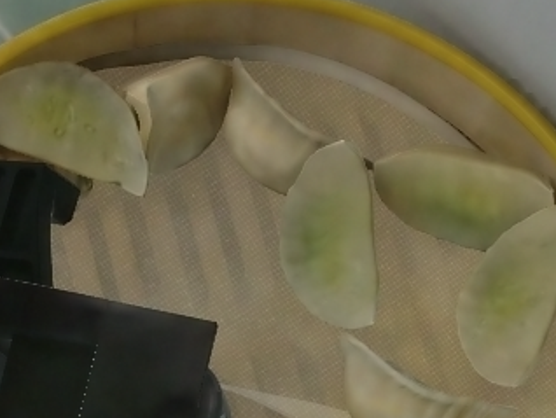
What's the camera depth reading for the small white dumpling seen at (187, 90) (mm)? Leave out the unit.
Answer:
792
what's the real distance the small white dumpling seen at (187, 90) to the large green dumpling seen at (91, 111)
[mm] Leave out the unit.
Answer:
33
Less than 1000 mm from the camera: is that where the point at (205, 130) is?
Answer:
yes
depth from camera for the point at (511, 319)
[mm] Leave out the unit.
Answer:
781
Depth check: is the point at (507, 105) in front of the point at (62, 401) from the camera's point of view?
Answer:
no
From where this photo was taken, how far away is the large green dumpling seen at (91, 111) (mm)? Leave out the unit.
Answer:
781
